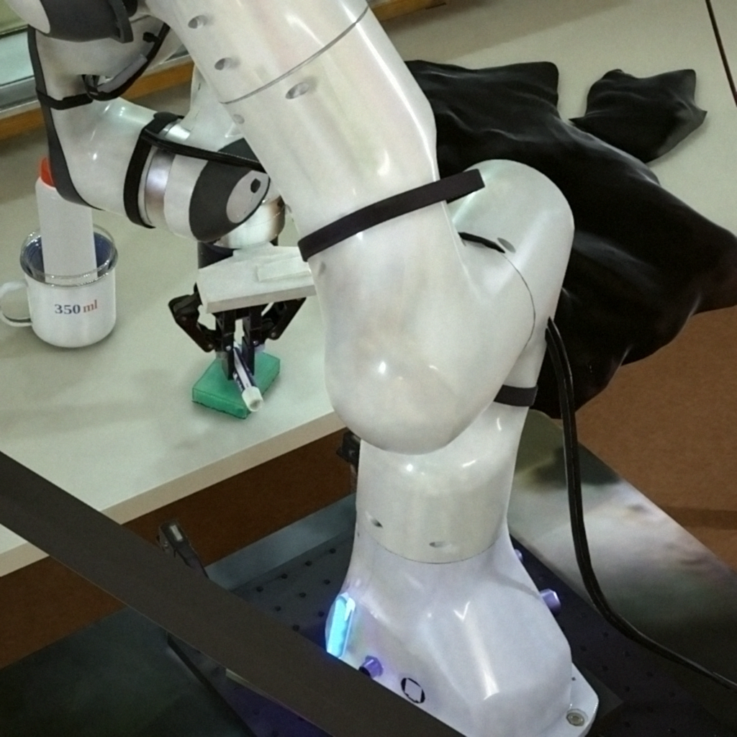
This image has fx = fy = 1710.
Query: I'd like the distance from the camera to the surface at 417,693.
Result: The camera sees the surface at 417,693 at a depth of 4.1 ft.
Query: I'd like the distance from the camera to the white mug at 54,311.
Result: The camera sees the white mug at 54,311 at a depth of 5.7 ft.
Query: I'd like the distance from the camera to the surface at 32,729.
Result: The camera sees the surface at 32,729 at a depth of 4.3 ft.
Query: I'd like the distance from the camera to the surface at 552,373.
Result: The camera sees the surface at 552,373 at a depth of 6.0 ft.
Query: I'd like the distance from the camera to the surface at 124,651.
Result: The camera sees the surface at 124,651 at a depth of 4.5 ft.
